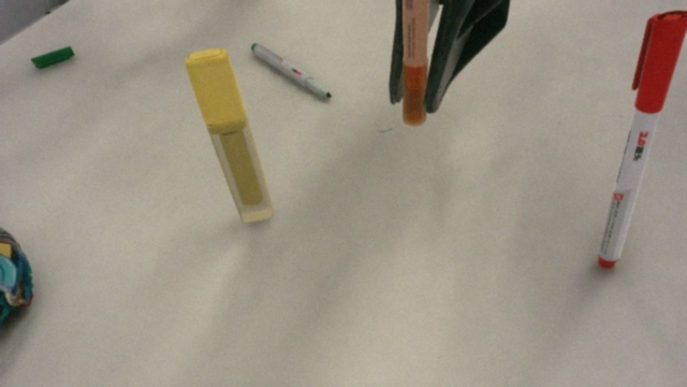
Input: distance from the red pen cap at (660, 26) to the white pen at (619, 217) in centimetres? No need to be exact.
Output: 10
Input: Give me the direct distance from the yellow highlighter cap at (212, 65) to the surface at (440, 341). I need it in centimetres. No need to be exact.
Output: 18
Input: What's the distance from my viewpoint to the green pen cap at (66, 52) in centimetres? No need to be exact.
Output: 60
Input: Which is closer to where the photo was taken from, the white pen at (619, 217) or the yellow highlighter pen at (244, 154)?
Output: white pen
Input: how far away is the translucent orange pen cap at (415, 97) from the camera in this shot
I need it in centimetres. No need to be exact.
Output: 28
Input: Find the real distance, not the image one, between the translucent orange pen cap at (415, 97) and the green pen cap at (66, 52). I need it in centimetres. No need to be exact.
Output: 48
